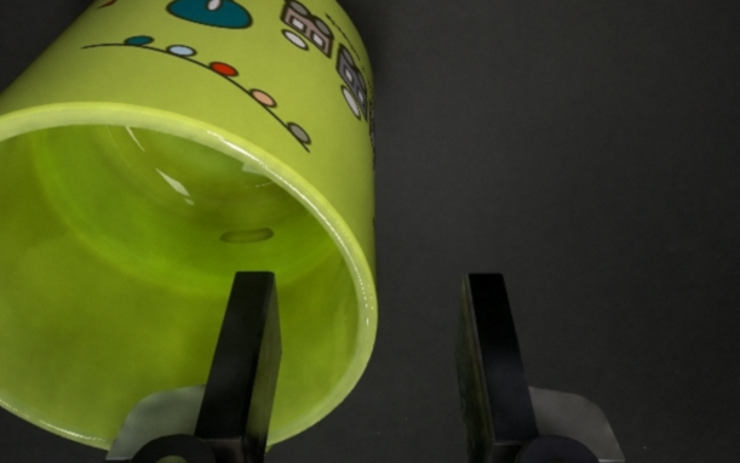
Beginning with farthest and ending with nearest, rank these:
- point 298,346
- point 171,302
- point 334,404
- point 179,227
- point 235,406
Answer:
point 179,227
point 171,302
point 298,346
point 334,404
point 235,406

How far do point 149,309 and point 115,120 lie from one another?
0.291ft

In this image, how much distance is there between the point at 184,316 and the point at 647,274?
6.31 inches

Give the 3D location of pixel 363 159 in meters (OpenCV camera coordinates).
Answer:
(-0.001, -0.015, 0.144)

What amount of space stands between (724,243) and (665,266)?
0.067 feet

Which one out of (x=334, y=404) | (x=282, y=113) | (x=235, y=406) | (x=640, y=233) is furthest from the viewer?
(x=640, y=233)

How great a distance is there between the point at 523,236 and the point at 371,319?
0.400 ft

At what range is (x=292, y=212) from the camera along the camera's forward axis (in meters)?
0.21

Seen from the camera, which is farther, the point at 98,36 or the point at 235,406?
the point at 98,36

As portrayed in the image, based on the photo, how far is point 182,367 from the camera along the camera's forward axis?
168mm

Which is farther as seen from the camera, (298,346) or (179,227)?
(179,227)

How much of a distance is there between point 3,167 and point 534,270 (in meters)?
0.17

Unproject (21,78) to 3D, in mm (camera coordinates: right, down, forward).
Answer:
(-61, -27, 122)

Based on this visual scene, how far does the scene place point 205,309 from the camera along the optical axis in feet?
0.61

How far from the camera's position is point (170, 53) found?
119 millimetres

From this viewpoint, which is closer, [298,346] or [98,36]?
[98,36]

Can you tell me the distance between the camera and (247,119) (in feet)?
0.36

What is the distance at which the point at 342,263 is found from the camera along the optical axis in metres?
0.17

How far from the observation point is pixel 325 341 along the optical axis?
15.4 centimetres

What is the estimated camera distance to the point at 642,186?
0.22 metres

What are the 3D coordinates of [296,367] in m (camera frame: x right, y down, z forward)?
(-0.017, 0.031, 0.157)

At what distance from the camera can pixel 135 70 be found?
4.39 inches

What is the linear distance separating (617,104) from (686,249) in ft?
0.21
